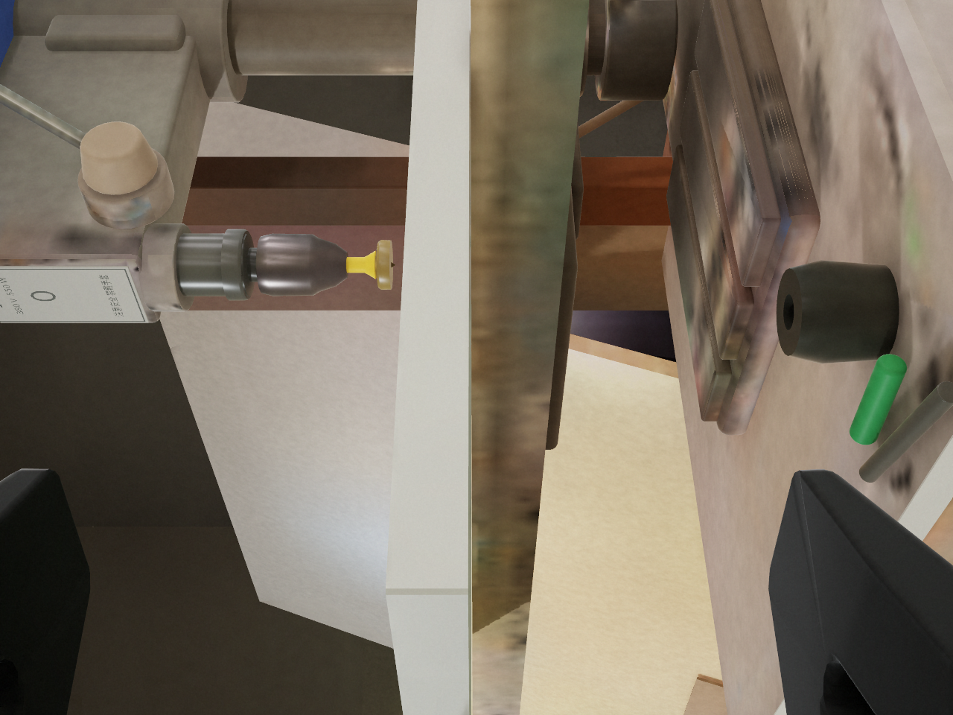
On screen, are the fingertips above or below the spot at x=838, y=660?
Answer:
above
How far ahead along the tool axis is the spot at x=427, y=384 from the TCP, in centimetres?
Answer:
14.5 cm
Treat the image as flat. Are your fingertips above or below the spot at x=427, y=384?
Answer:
below
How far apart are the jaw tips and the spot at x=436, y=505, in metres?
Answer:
0.158 m
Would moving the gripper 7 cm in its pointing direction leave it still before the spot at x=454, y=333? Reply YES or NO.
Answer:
YES
